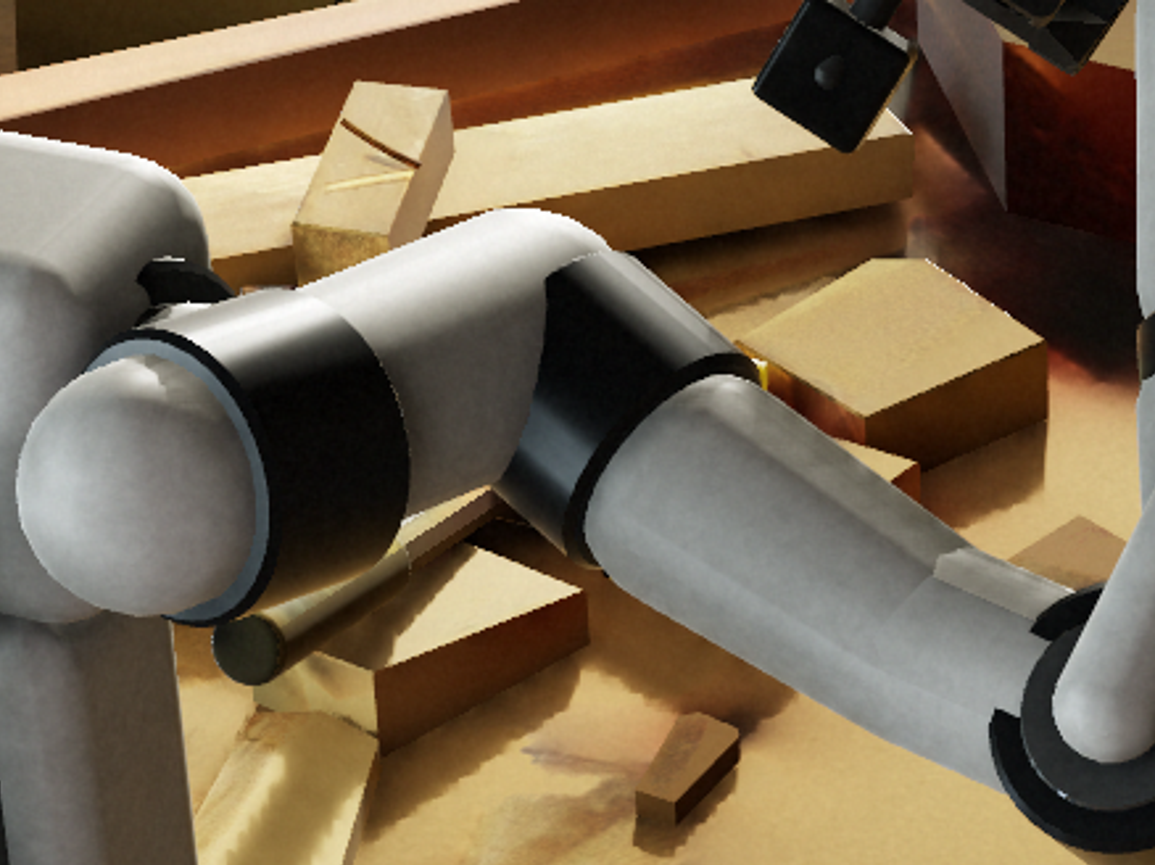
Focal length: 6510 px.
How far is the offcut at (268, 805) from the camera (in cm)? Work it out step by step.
Real size ≈ 6.5 cm
Edge pixels: (211, 789), (361, 833)
Size in pixels = √((361 − 211)² + (833 − 789)²) = 156 px
Depth = focal length × real size / size in pixels = 6510 × 6.5 / 156 = 271.2 cm
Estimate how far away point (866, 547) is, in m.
2.053
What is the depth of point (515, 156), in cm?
296.7
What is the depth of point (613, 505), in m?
2.084
